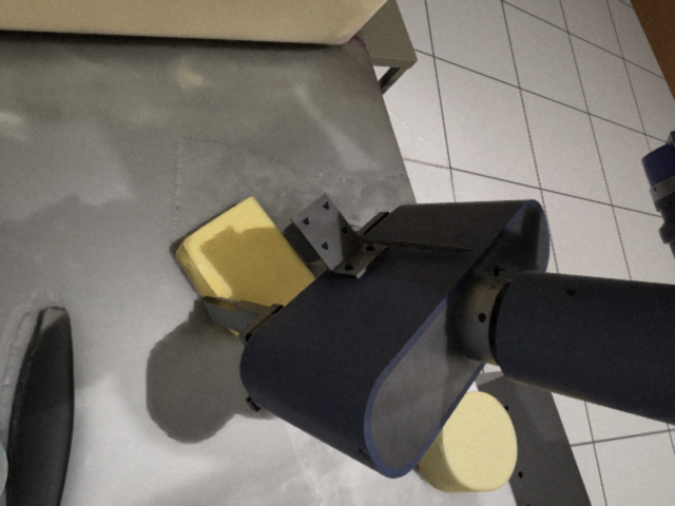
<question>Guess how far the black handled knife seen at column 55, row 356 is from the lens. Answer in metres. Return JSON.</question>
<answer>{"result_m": 0.268}</answer>
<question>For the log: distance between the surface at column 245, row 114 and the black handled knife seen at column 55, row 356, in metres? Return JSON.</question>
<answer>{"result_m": 0.222}</answer>
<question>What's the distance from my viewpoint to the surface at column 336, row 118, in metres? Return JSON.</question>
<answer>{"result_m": 0.434}</answer>
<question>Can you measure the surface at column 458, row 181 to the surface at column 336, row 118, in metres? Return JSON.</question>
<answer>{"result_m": 1.392}</answer>
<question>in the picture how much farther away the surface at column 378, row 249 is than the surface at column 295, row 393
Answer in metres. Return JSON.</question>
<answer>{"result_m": 0.056}</answer>
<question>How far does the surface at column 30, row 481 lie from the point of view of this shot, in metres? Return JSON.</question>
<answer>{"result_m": 0.247}</answer>
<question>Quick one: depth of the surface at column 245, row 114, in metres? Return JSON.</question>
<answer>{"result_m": 0.388}</answer>
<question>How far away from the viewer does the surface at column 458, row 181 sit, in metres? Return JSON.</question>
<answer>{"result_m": 1.749}</answer>
